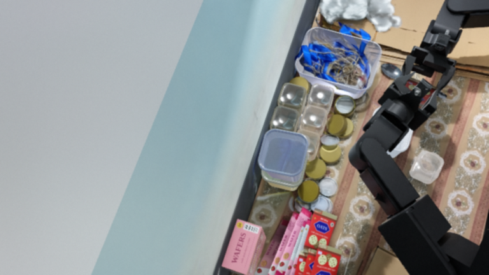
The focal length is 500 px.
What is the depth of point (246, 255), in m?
1.100
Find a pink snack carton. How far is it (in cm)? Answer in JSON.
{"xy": [255, 240], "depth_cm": 110.9}
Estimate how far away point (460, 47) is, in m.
1.394
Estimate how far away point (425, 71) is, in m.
1.180
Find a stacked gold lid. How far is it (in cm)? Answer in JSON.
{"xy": [337, 125], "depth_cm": 134.1}
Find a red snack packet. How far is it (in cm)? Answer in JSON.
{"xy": [323, 262], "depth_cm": 123.0}
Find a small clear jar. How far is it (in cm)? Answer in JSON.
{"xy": [427, 163], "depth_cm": 131.4}
